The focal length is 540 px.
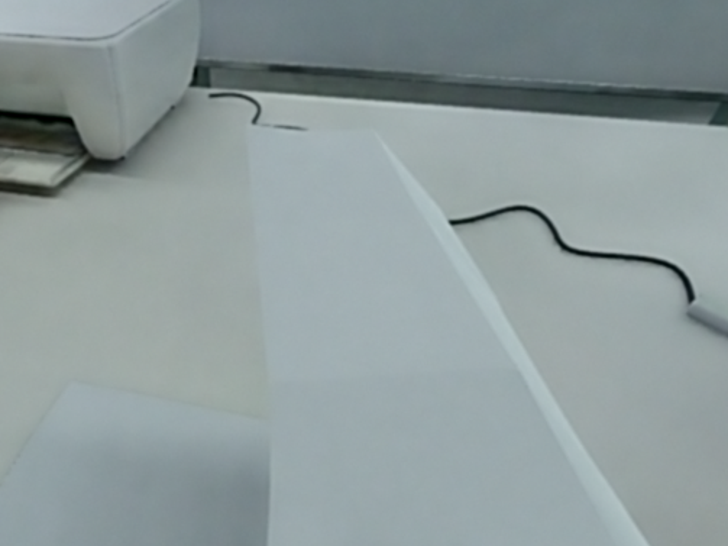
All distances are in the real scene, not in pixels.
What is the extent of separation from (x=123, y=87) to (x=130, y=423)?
0.402 metres

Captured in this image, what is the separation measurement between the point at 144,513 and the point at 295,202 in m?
0.226

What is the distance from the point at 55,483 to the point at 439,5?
83.6 cm

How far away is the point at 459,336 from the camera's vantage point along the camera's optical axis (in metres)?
0.127

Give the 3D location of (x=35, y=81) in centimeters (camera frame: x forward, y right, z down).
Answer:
(55.7, -36.9, -21.5)

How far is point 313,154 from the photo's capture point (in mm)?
216

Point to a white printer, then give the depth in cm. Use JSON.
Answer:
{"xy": [120, 57], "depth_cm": 55.8}

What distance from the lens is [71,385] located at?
0.355 m

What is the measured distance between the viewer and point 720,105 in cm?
97.6

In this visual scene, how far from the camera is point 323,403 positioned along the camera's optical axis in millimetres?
107

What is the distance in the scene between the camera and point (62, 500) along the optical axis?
0.933ft

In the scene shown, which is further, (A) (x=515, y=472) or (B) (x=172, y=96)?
(B) (x=172, y=96)

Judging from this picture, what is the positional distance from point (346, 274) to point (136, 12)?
0.635 metres

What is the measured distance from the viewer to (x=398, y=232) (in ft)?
0.557

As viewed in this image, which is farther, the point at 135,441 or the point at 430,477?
the point at 135,441

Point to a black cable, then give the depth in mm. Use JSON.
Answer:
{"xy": [704, 306], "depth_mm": 517}

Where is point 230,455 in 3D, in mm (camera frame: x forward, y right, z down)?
(334, -89, 121)

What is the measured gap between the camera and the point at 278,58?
918mm

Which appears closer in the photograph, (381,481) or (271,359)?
(381,481)
